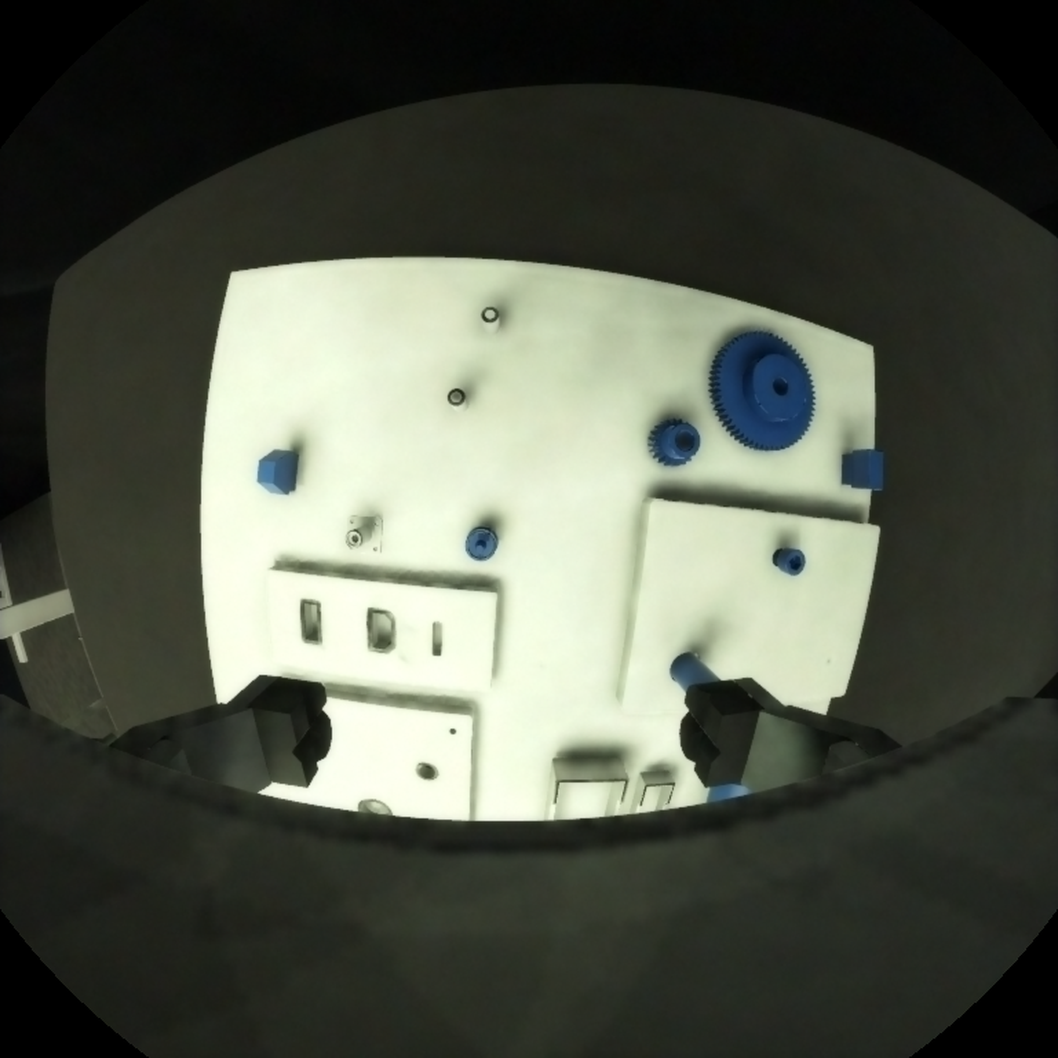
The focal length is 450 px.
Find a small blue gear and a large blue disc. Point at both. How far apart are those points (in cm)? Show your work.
Small blue gear: pixel (674, 451), depth ≈ 18.7 cm
Large blue disc: pixel (751, 411), depth ≈ 19.8 cm
Gap in the image plane ≈ 5.2 cm
Depth gap = 19.8 - 18.7 = 1.1 cm
Straight-line distance = √(gap in the image plane² + depth gap²) = √(5.2² + 1.1²) = 5.3 cm
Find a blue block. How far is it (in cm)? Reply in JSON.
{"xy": [272, 470], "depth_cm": 17.4}
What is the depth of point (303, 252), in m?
0.192
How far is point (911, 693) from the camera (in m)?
0.245
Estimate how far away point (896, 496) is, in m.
0.225
